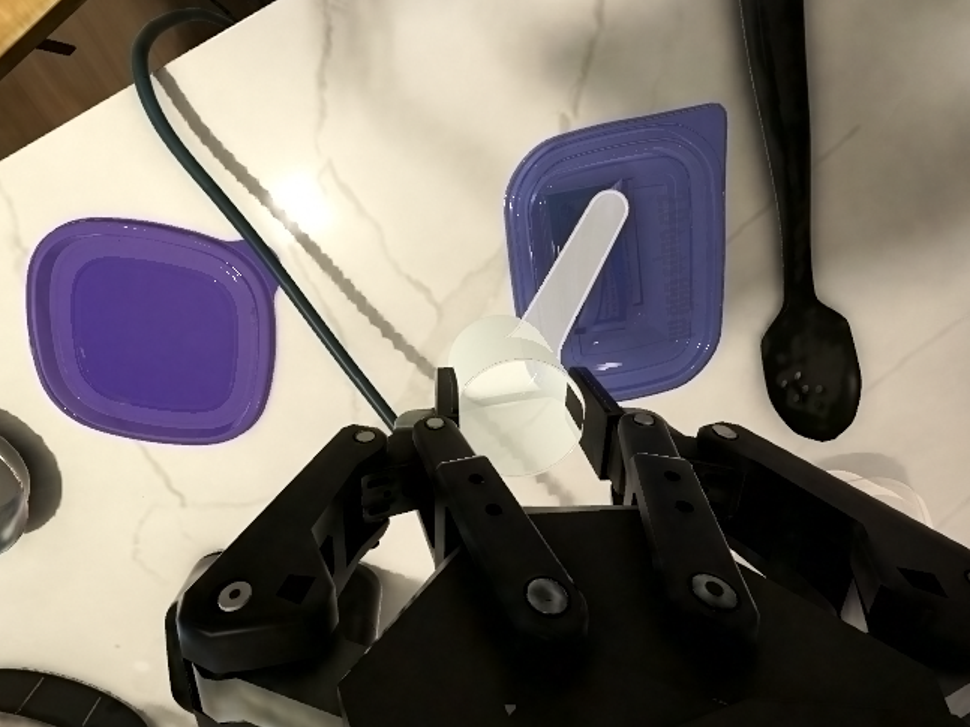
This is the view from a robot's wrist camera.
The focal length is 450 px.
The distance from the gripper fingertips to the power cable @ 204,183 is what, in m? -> 0.217m
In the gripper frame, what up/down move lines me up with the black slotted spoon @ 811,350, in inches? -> down 2.0in
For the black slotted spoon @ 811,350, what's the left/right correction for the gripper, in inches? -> right 10.2in
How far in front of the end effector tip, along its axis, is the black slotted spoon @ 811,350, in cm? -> 16.1cm
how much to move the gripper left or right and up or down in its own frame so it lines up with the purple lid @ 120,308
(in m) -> left 0.251m / down 0.016m
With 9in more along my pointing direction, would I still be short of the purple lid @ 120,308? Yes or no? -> no
